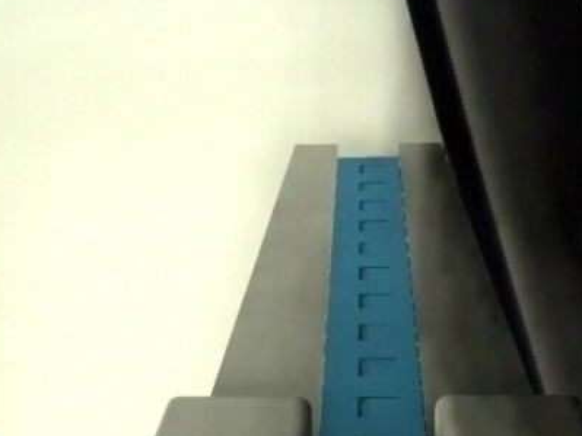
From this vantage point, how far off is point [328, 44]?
0.112 m
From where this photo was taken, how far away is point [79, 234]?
0.110 m
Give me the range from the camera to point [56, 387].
0.112 m
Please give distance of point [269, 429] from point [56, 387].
0.075 m
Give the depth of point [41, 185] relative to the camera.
0.108 m
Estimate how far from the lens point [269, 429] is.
0.042 m
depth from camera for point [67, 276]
0.110 m
